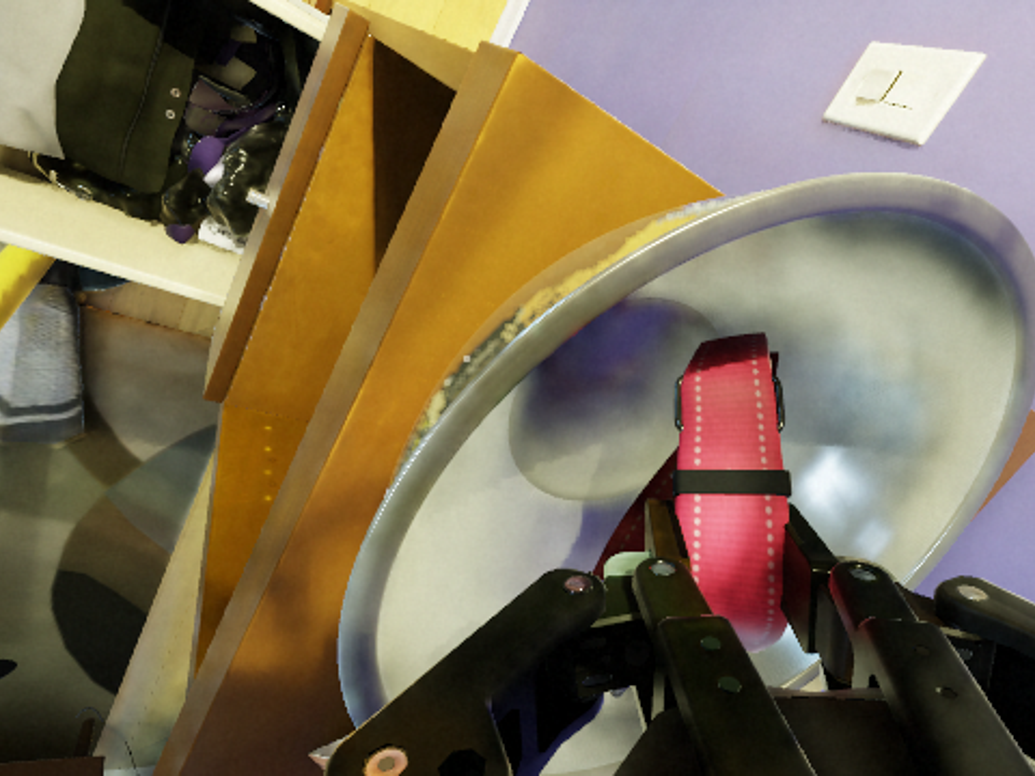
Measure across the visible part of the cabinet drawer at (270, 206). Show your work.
Real span ≈ 34.6 cm
Edges: (204, 376), (348, 8)
Apparent span = √((348 − 204)² + (376 − 8)²) = 395 px
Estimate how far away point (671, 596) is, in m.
0.112
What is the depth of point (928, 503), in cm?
20.8
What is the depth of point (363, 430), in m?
0.175
